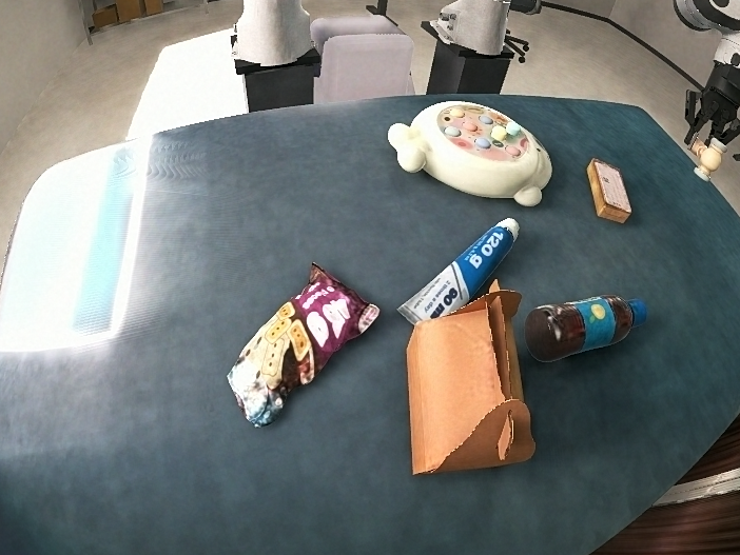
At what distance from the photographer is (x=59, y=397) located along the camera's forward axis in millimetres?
289

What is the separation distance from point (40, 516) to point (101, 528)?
7.9cm

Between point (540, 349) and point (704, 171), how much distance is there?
0.459m

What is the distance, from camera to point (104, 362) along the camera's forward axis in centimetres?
31.9

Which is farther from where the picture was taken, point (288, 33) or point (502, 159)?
point (288, 33)

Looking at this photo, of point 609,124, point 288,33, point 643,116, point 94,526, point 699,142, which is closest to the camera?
point 94,526

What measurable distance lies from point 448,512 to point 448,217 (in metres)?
0.334

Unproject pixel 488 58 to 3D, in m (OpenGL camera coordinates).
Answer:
(0.286, 0.533, -0.789)

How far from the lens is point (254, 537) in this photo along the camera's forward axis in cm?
25.3

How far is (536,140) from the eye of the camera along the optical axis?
53.6 centimetres

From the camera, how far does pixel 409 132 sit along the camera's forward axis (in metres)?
0.494

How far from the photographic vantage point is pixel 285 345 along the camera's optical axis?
0.330m

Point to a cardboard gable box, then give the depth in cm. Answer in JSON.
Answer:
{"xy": [460, 380], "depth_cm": 26.3}

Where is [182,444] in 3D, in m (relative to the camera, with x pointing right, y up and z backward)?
(-0.167, -0.149, -0.289)

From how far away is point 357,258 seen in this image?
16.43 inches

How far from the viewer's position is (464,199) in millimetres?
486

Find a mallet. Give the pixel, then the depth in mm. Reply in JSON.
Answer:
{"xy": [707, 165], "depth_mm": 423}

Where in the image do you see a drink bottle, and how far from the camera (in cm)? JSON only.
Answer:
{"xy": [596, 321], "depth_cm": 33.3}

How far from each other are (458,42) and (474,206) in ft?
1.829

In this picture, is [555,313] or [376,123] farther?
[376,123]
